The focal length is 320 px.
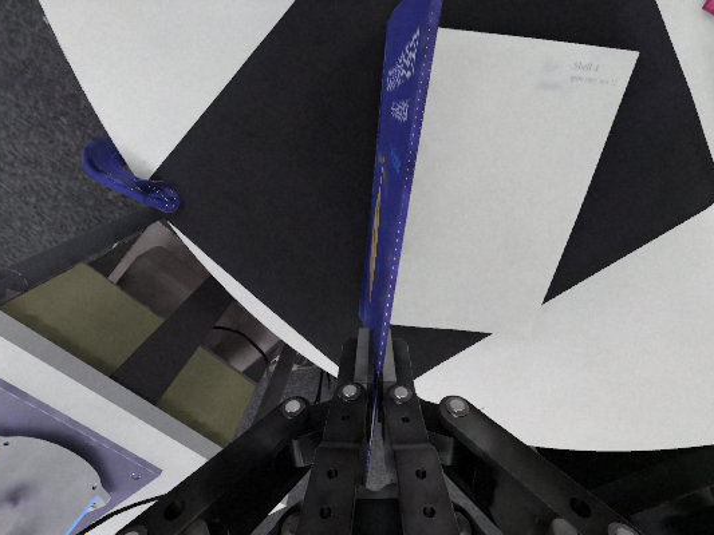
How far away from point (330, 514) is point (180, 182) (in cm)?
32.9

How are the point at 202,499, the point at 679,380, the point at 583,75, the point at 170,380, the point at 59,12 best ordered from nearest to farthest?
the point at 202,499 → the point at 583,75 → the point at 59,12 → the point at 679,380 → the point at 170,380

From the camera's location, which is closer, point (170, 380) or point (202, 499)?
point (202, 499)

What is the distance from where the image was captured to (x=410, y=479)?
0.080 meters

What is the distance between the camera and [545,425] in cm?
44.6

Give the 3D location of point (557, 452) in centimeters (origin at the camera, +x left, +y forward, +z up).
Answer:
(-72.2, 112.7, -66.5)

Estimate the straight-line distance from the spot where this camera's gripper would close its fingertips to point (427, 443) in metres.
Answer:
0.066

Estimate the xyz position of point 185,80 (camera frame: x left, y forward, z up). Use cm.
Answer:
(14.6, 28.4, 16.0)

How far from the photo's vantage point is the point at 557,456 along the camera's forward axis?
1.118m

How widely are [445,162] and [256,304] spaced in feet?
0.856

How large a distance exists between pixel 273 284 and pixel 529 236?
267mm

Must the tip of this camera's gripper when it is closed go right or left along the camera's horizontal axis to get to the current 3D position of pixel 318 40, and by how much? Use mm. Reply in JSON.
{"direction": "left", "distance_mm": 40}

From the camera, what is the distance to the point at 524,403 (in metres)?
0.429

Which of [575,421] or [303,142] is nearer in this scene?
[303,142]

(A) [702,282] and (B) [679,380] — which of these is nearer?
(A) [702,282]

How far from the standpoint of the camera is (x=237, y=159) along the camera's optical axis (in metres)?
0.309

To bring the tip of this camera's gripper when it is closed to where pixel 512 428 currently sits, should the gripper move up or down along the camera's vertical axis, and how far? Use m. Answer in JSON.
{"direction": "down", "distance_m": 0.193}

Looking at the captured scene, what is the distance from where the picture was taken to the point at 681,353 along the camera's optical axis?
374 millimetres

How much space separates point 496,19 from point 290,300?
0.323m

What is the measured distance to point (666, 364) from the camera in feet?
1.257

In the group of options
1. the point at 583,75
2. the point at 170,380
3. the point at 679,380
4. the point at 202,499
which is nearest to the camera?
the point at 202,499

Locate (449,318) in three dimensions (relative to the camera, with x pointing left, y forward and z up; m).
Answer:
(-0.096, 0.330, -0.053)

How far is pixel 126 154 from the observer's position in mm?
317

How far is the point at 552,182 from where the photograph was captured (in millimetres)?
261

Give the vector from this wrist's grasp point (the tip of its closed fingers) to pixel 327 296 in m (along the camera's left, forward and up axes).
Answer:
(0.042, 0.214, 0.005)

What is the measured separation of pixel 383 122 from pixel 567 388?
0.411m

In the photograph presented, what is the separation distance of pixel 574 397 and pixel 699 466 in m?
0.951
